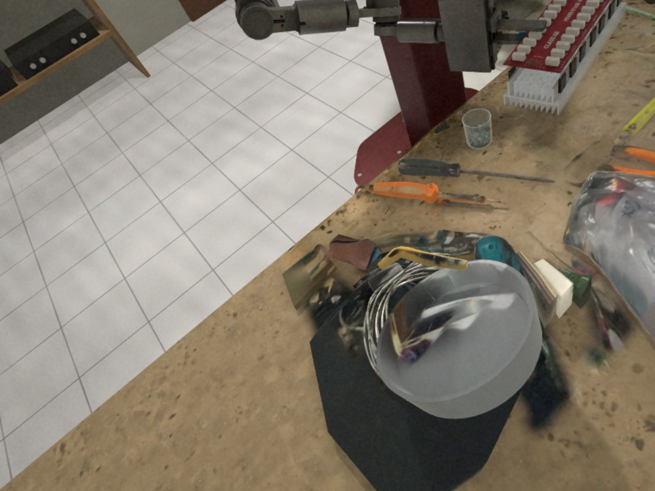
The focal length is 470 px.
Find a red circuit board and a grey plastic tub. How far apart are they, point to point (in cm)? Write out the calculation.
Red circuit board: pixel (534, 53), depth ≈ 78.7 cm
Grey plastic tub: pixel (444, 363), depth ≈ 49.4 cm
Gap in the image plane ≈ 48.1 cm
Depth gap = 78.7 - 49.4 = 29.3 cm
Distance = √(gap in the image plane² + depth gap²) = √(48.1² + 29.3²) = 56.3 cm
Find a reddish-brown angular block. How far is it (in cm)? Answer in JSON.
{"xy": [348, 250], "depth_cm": 71.1}
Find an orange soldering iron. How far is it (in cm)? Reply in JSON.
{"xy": [432, 190], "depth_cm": 73.7}
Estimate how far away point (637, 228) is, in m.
0.56
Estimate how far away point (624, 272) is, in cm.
54.1
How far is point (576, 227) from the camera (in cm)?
62.7
